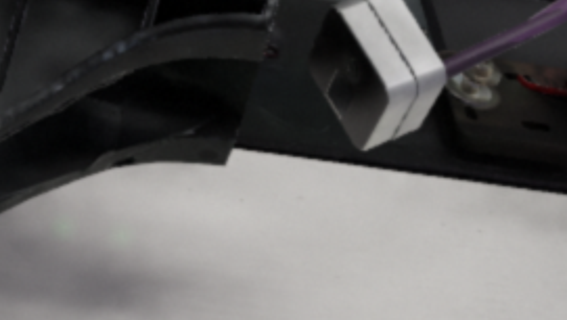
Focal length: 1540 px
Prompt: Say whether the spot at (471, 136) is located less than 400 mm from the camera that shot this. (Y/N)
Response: N

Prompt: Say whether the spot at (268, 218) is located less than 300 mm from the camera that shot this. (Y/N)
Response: N

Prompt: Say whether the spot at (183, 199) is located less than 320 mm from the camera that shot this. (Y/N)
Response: N

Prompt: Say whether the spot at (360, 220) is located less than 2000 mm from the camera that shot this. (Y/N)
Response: Y

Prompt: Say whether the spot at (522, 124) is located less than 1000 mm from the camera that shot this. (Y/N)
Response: Y

